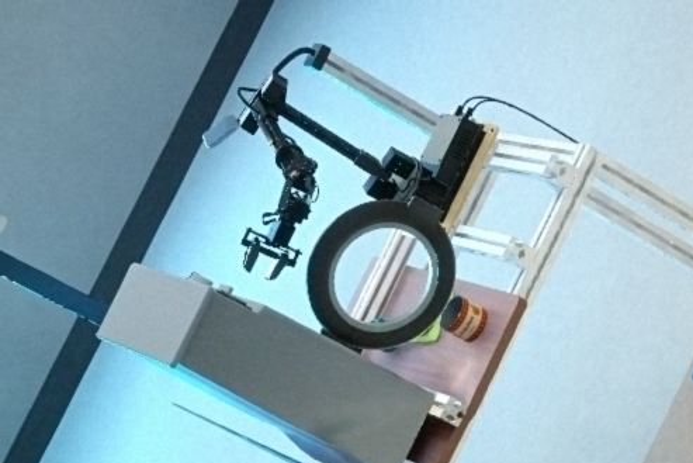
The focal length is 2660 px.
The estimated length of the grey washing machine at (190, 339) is 0.6m.
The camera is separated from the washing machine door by 4.3m.
